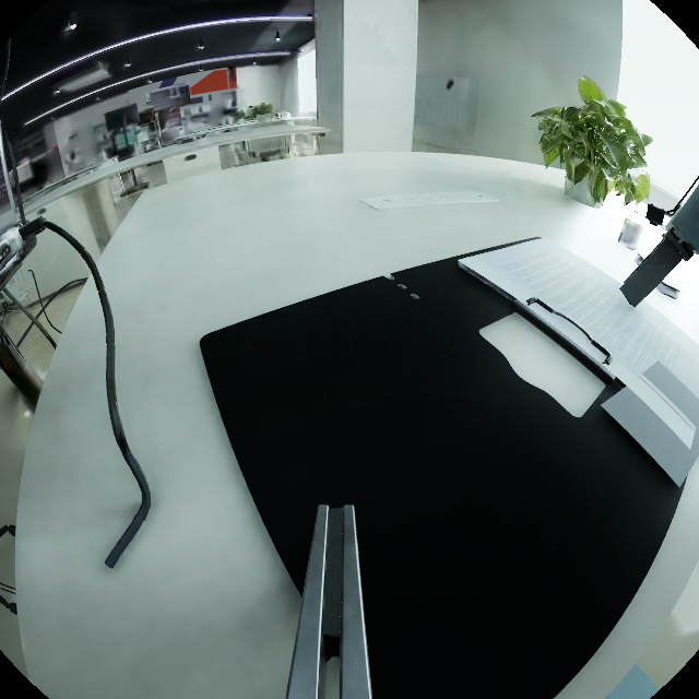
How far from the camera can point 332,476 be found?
15.8cm

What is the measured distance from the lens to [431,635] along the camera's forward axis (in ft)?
0.32

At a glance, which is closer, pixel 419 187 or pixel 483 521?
pixel 483 521

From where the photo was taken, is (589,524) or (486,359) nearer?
(589,524)

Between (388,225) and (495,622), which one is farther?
(388,225)

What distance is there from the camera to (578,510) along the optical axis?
5.16 inches

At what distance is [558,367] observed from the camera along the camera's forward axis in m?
0.22

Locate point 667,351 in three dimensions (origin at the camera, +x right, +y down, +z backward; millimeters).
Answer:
(339, 2, -217)

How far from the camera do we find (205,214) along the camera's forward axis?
0.49 m

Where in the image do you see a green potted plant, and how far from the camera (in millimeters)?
(602, 179), 535 millimeters

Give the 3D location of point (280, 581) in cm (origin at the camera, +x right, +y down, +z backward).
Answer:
(-3.3, 10.9, -11.9)

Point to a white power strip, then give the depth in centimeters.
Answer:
(386, 202), 49.1 centimeters

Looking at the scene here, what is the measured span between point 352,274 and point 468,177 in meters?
0.64

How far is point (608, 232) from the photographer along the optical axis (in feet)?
1.69

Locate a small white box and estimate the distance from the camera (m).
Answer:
[628,237], 0.444 m

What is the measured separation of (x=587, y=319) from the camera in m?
0.25

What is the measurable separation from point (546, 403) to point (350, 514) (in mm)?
162

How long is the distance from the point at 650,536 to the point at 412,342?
0.732ft

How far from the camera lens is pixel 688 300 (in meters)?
0.32

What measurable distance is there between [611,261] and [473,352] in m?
0.41
